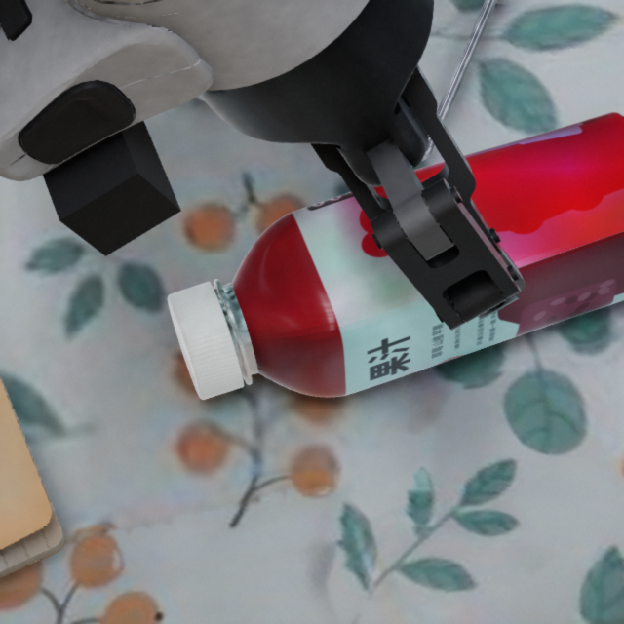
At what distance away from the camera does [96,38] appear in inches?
16.70

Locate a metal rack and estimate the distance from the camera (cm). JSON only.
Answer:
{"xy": [455, 81], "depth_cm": 71.0}

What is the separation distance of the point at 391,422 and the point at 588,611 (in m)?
0.10

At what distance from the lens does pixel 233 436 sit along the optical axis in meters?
0.64

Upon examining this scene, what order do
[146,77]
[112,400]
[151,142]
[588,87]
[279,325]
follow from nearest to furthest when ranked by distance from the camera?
1. [146,77]
2. [151,142]
3. [279,325]
4. [112,400]
5. [588,87]

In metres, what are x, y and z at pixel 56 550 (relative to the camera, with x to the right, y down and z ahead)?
(-0.092, 0.086, 0.621)

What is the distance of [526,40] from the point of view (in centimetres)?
73.0

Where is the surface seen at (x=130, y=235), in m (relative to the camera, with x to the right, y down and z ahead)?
(-0.050, -0.021, 0.472)

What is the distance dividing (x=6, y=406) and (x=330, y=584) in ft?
0.45

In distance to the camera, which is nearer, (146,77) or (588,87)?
(146,77)

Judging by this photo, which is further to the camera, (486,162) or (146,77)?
(486,162)

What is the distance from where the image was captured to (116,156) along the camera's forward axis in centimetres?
45.5

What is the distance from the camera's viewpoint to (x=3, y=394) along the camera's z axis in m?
0.64

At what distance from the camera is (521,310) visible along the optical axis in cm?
63.1

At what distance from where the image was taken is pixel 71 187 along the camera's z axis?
1.500ft

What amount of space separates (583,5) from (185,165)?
0.18 meters

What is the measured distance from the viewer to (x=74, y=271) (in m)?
0.68

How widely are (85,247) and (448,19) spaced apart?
0.611ft
